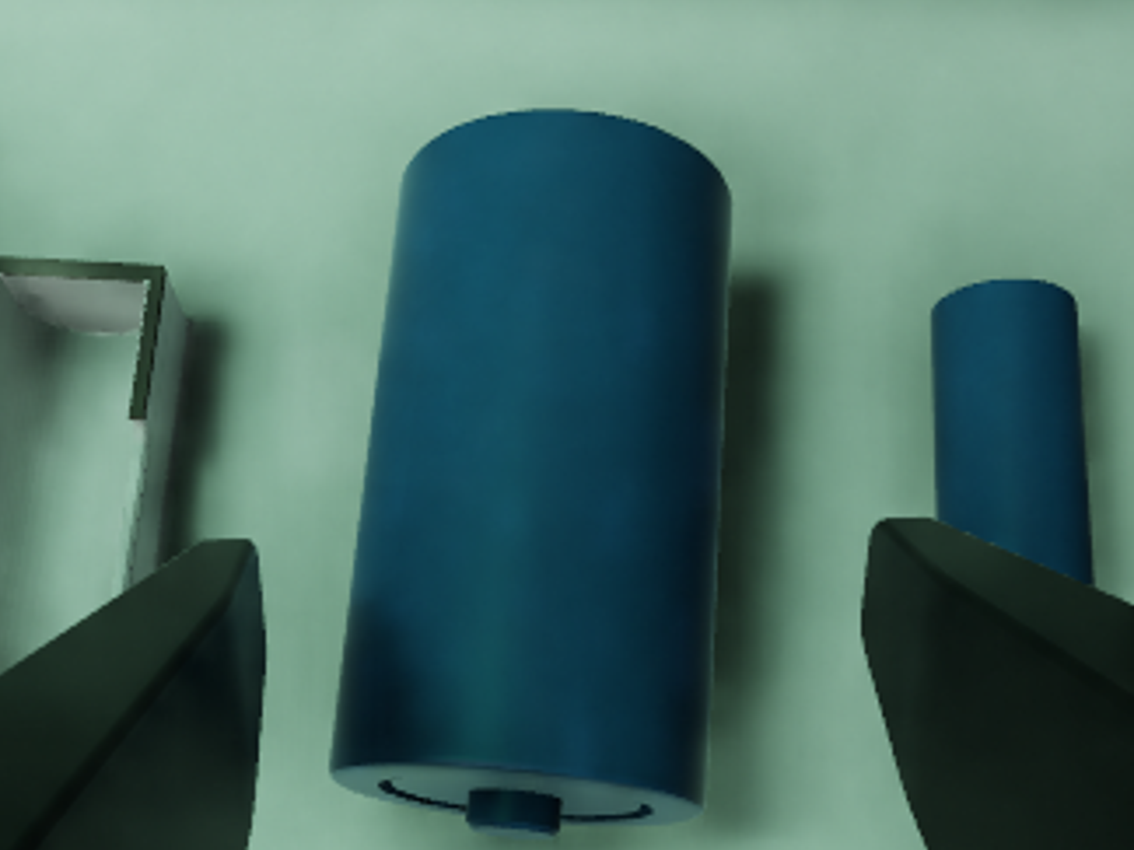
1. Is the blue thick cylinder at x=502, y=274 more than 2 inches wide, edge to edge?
Nope.
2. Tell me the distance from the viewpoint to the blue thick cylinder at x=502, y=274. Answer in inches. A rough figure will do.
I'd say 5 inches.
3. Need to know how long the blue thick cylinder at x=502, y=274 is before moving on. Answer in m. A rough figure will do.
I'd put the blue thick cylinder at x=502, y=274 at 0.06 meters.
